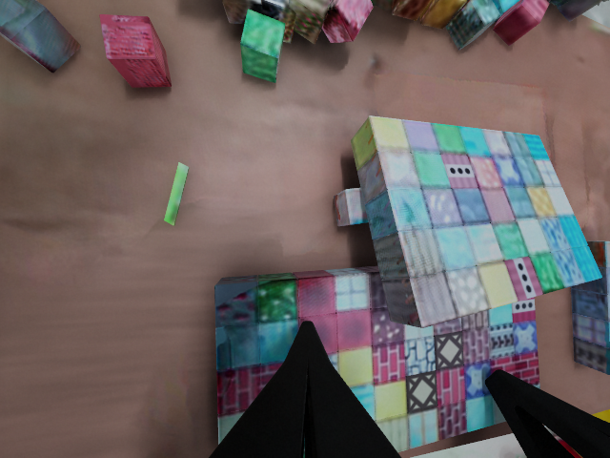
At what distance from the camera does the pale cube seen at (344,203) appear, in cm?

Around 12.2 cm

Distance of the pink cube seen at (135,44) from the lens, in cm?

Around 9.9 cm

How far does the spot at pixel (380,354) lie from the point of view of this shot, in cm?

Around 12.0 cm

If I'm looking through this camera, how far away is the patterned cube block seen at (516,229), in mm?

Around 118 mm

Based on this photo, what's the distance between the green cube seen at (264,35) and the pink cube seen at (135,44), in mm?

Around 60 mm

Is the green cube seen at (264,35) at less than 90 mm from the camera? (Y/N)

N

